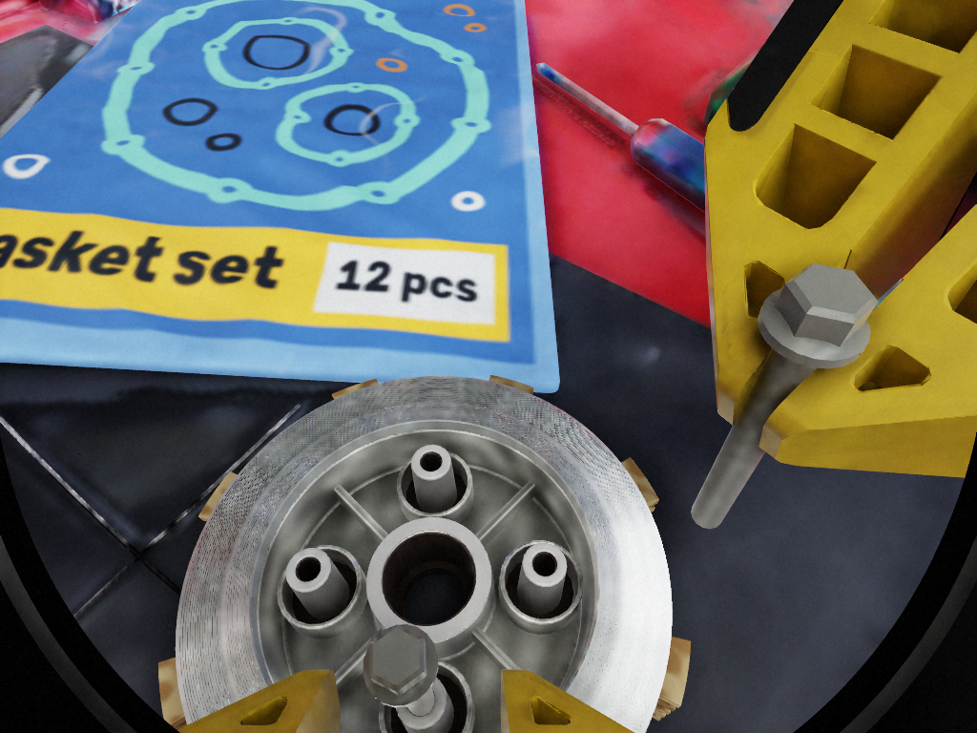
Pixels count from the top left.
To be level with the blue handled screwdriver, the gripper must still advance 8 inches.
In tool coordinates, the vertical delta from the gripper's pointing axis to the blue handled screwdriver is 2 inches up.
Counting only the direction the gripper points, point x=39, y=531 is ahead of the jaw tips by 3 inches.
The gripper's remaining advance to be level with point x=460, y=2 is 15 inches.
Relative to the jaws and in their own frame, point x=399, y=444 is 0 inches to the left, 0 inches up and 3 inches forward.
The sideways correction needed to align the end effector with the blue handled screwdriver is 3 inches to the right.
